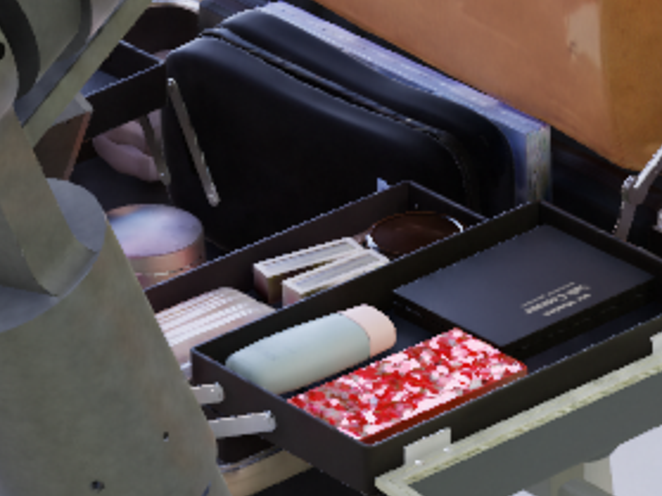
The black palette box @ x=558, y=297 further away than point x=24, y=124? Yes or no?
Yes
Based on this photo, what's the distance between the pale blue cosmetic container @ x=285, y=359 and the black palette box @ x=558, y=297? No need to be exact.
Approx. 17 centimeters
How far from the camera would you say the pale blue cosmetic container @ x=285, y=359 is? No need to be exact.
Approx. 320 centimeters
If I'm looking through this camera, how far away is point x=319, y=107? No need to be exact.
Approx. 352 centimeters
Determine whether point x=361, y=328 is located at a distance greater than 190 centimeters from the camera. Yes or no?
Yes
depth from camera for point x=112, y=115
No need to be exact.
Approx. 357 centimeters
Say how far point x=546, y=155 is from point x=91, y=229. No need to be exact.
Approx. 108 centimeters
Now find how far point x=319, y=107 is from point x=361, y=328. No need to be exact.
Approx. 32 centimeters
